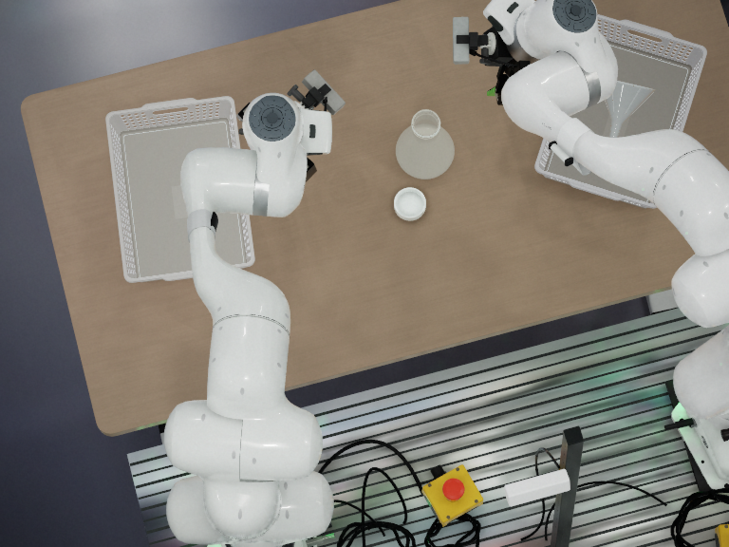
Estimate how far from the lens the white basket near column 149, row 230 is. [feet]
The camera is separated from the white basket near column 149, row 230 by 13.0 ft.

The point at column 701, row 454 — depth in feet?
The range from the camera to the point at column 701, row 454 is 13.0 ft.

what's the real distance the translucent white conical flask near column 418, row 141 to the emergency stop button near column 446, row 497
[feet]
The actual distance between the translucent white conical flask near column 418, row 141 and the emergency stop button near column 446, row 497 is close to 1.9 ft.

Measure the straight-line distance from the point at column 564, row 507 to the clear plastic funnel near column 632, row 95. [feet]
Straight-line distance, the point at column 564, row 507 to the clear plastic funnel near column 632, row 95: 2.4 ft.

